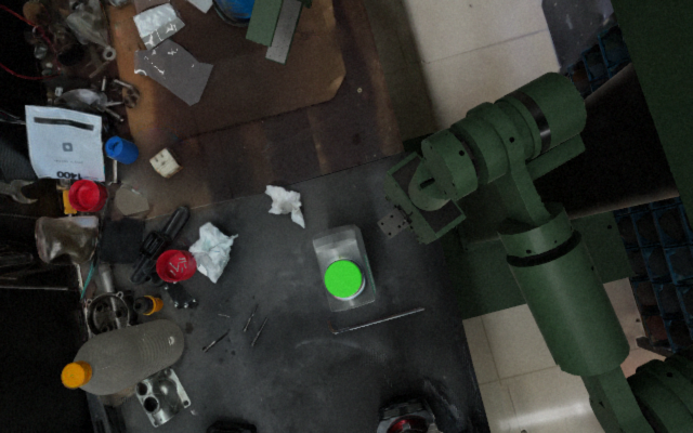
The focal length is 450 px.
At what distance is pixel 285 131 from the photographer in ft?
2.498

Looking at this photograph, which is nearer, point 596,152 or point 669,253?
point 596,152

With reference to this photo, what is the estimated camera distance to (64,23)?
812mm

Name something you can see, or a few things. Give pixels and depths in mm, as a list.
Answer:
- translucent plastic bag [166,71]: 767 mm
- translucent bottle [149,349]: 626 mm
- white printed sheet [77,132]: 723 mm
- silver metal casting [162,386]: 712 mm

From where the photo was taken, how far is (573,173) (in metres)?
0.550

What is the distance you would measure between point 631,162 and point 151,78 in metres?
0.741

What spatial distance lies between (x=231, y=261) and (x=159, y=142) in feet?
0.803

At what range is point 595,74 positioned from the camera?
140.1cm

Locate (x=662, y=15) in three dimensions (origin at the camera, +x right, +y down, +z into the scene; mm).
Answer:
(220, -140, 311)

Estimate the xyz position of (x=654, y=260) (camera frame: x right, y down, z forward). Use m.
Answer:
(0.906, 0.129, 1.317)

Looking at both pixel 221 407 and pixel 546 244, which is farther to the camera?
pixel 221 407

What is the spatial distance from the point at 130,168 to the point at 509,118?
66.4 cm

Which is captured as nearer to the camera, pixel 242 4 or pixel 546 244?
pixel 546 244

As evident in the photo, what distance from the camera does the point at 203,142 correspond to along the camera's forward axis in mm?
771

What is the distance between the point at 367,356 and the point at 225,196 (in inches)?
13.91

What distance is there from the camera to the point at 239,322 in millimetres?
734

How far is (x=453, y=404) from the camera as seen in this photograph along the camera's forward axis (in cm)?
69.6

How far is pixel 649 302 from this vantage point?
1.411m
